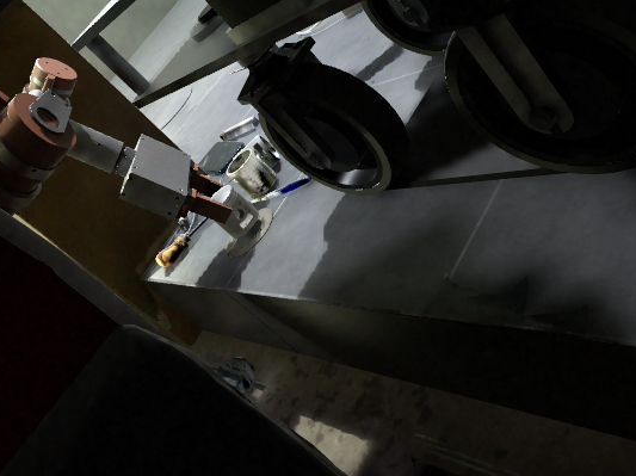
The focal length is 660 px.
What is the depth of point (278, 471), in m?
0.285
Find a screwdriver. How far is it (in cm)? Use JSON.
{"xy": [167, 261], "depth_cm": 114.6}
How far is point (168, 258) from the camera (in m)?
1.145
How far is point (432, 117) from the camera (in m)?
0.826
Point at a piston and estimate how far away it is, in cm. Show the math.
Position in the image: (252, 173)
Edges: (239, 186), (263, 162)
Apparent size = sqrt((263 - 239)^2 + (186 - 162)^2) = 34 px
Real size: about 5.4 cm
Depth = focal length * real size / apparent size = 660 * 5.4 / 34 = 104.8 cm
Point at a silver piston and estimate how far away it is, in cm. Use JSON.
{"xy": [227, 197], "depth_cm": 96.5}
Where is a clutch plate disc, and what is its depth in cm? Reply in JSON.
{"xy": [234, 249], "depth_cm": 101.4}
